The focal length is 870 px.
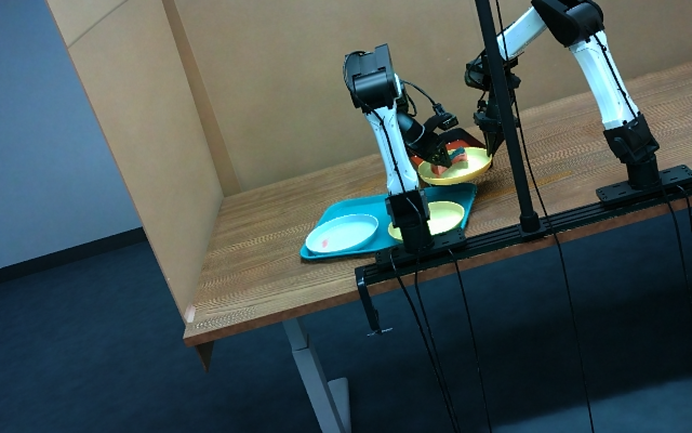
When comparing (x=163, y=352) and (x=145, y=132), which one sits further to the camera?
(x=163, y=352)

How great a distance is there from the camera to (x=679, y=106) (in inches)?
89.24

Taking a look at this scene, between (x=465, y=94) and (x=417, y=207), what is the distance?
0.816m

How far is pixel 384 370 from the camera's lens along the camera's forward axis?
2888mm

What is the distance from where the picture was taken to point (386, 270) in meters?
1.898

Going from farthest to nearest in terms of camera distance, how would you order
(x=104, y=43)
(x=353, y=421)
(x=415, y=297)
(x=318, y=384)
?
(x=415, y=297) → (x=353, y=421) → (x=318, y=384) → (x=104, y=43)

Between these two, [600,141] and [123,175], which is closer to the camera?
[123,175]

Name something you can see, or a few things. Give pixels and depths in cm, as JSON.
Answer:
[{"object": "white plate", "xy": [346, 237], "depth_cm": 213.1}]

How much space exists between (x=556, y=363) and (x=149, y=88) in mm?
1451

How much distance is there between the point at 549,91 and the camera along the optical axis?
8.409ft

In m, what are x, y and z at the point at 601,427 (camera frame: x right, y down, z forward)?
(0.693, 0.570, 2.352)

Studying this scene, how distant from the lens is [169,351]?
11.296 ft

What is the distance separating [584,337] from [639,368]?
24.2 cm

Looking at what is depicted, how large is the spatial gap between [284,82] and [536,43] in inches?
29.00

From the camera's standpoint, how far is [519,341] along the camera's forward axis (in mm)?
2812

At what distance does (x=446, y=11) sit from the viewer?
245.8 centimetres

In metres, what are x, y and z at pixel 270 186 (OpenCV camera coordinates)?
(-0.228, -0.090, 2.630)

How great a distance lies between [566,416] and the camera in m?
2.432
